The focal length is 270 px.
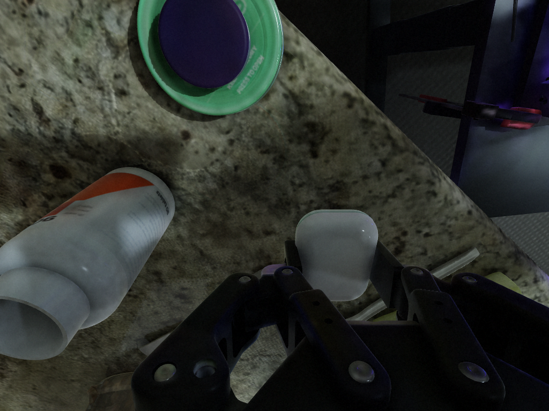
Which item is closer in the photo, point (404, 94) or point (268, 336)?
point (268, 336)

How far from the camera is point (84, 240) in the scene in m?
0.109

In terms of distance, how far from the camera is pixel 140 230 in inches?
5.41

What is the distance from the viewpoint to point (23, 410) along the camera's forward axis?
0.307 metres

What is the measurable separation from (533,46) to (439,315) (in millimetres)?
450

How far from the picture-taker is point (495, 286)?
104 mm

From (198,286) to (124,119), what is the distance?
0.138 meters

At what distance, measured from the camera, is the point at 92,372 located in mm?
276

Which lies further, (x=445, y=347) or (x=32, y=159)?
(x=32, y=159)

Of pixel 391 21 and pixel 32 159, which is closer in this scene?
pixel 32 159

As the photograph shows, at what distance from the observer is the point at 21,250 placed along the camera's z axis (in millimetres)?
100

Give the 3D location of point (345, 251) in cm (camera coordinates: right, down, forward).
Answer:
(3.7, 2.4, 14.1)

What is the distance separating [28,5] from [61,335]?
0.526 ft

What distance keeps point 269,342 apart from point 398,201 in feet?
0.587

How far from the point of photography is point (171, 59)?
0.397ft

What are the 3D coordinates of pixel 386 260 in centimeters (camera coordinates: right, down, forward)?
(5.6, 2.7, 13.3)

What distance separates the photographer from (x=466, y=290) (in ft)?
0.345
